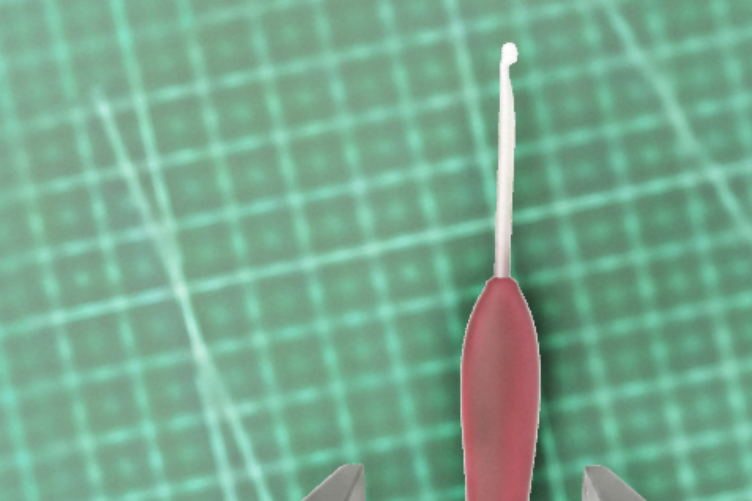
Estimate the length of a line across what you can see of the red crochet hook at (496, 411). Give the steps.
True size ≈ 1.2 cm
Edge pixels: (460, 411), (538, 411)
Size in the image = 538 - 460 = 78 px
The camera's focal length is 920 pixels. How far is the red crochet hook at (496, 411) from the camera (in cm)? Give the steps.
Distance = focal length × true size / size in the image = 920 × 1.2 / 78 = 14.2 cm
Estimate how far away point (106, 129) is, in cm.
14.3
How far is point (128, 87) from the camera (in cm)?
14.3
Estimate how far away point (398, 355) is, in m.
0.144
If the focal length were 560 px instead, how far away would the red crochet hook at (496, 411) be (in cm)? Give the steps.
Distance = focal length × true size / size in the image = 560 × 1.2 / 78 = 8.6 cm
